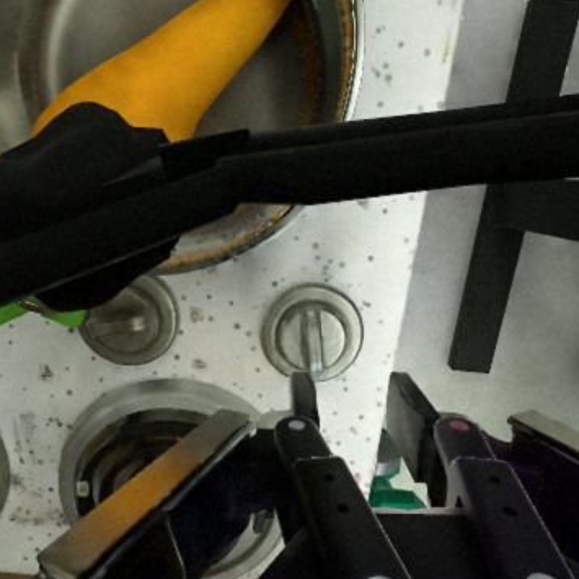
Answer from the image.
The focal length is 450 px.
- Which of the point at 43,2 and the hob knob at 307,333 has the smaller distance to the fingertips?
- the hob knob at 307,333
